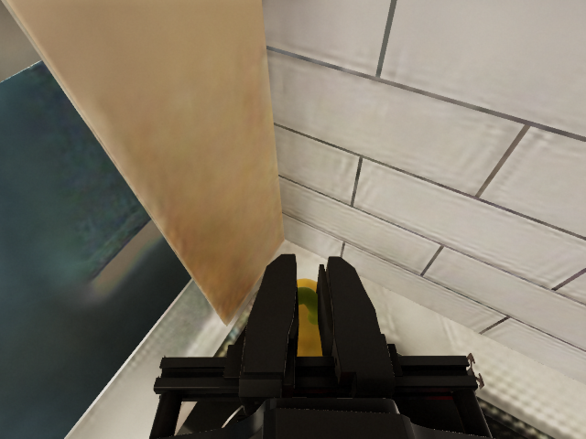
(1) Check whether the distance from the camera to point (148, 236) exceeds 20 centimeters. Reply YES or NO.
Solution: YES
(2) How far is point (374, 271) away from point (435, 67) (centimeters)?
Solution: approx. 14.2 centimeters
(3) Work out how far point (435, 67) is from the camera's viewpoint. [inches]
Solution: approx. 4.1 inches
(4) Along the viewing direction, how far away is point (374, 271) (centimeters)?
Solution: approx. 21.8 centimeters
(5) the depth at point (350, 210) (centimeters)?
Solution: approx. 18.2 centimeters
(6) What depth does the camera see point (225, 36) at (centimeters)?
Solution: approx. 10.6 centimeters
